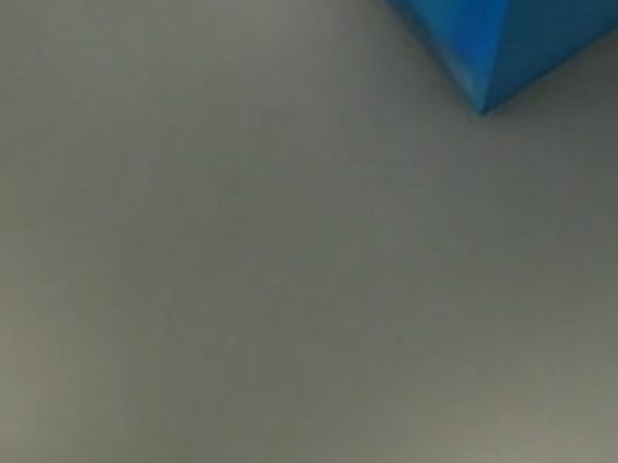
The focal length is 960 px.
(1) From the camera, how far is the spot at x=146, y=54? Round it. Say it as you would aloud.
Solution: forty-three centimetres
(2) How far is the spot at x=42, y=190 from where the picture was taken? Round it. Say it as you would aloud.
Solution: forty-one centimetres
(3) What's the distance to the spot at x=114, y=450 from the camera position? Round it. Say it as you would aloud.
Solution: thirty-eight centimetres
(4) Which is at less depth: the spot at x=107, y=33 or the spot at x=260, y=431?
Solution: the spot at x=260, y=431
